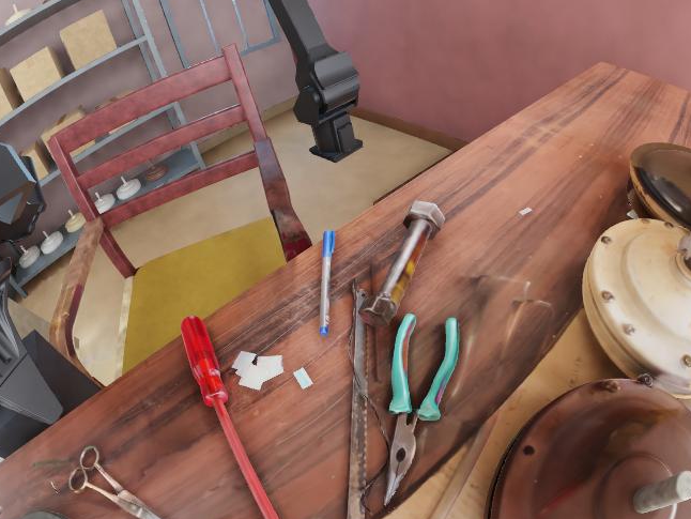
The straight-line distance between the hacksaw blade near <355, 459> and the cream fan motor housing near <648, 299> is 0.252 m.
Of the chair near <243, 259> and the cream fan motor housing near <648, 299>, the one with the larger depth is the chair.
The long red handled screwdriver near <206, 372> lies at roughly 0.299 m from the camera.
